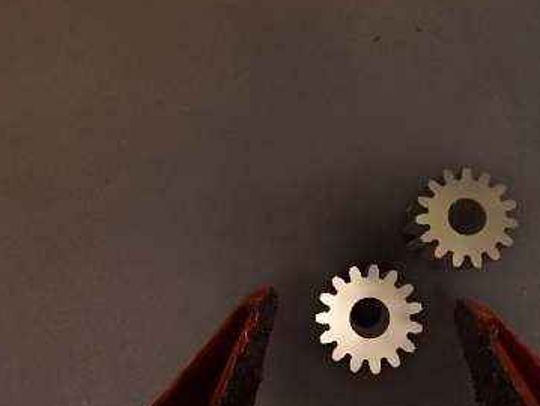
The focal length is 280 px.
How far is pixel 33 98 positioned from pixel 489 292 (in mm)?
256

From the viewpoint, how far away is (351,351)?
0.310 ft

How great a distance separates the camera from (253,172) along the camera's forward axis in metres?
0.155

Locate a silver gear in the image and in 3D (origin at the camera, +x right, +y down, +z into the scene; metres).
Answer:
(436, 238), at (0.067, 0.014, 0.097)

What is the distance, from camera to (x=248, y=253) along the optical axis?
14.3 centimetres

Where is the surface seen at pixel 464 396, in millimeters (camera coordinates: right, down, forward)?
(87, 88, 95)

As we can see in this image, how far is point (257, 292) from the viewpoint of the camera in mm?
92

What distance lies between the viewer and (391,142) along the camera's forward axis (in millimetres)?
139

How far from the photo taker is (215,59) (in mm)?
179

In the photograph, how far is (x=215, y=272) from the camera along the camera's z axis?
14.5 centimetres

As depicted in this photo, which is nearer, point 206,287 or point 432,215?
point 432,215

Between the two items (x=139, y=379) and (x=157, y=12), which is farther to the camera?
(x=157, y=12)

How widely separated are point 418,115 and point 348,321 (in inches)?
4.37

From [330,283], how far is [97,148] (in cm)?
14.0

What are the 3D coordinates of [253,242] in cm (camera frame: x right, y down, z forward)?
(-0.5, 2.2, 14.4)

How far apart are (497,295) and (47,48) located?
0.884ft

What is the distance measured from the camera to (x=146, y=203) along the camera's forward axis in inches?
6.51
